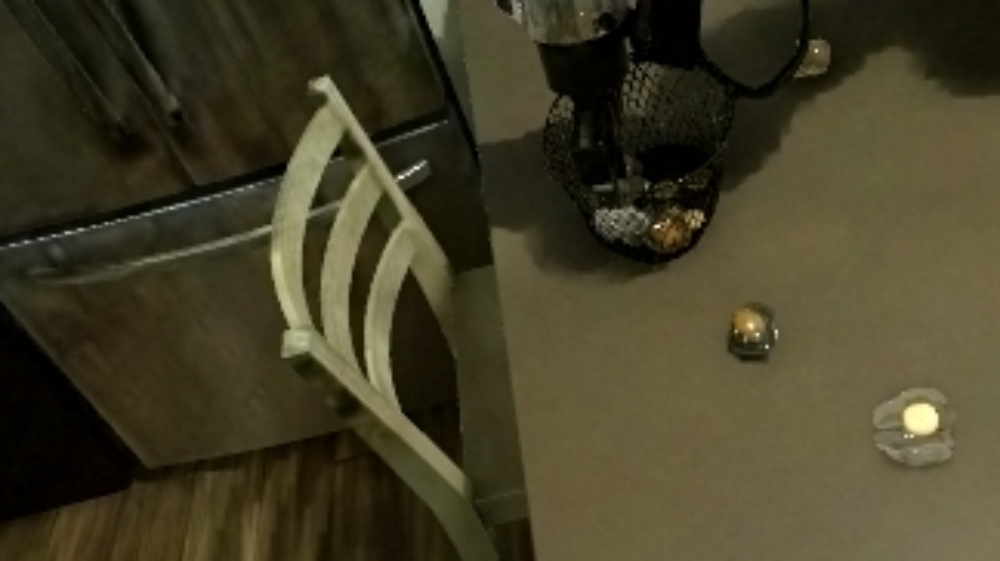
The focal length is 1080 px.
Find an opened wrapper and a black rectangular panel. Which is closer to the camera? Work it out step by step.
Opened wrapper: at (893, 442), depth ≈ 77.2 cm
Black rectangular panel: at (23, 460), depth ≈ 209.5 cm
Compare the depths: 77.2 < 209.5
Closer: opened wrapper
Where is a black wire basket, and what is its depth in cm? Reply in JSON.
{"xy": [662, 149], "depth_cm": 107.7}
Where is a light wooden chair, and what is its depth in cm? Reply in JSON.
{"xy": [368, 411], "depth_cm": 102.8}
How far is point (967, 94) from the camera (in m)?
1.023
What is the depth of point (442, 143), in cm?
168.1
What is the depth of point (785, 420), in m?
0.815
